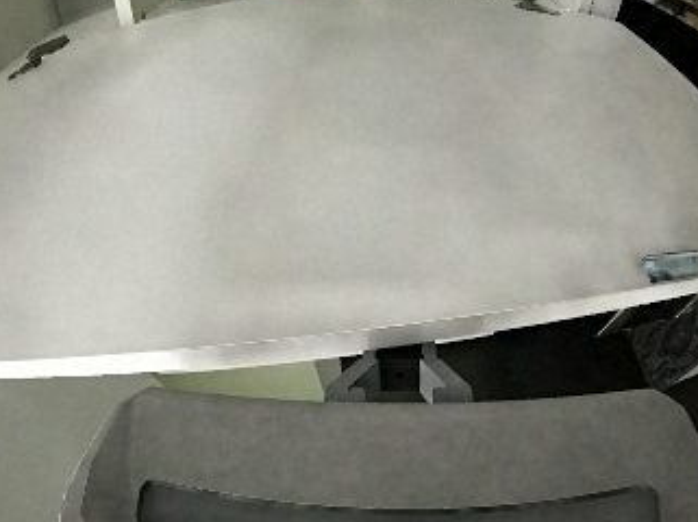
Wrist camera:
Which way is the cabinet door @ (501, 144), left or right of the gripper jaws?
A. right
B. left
A
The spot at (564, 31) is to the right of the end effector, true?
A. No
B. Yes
B
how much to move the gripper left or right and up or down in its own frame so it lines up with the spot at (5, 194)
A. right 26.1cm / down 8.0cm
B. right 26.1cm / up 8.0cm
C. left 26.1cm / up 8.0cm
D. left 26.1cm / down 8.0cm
C
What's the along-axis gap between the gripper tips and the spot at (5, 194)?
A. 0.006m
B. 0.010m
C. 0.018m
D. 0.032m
D
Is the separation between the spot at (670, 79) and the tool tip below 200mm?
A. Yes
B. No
B
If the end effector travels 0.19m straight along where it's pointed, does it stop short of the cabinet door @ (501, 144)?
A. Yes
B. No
B
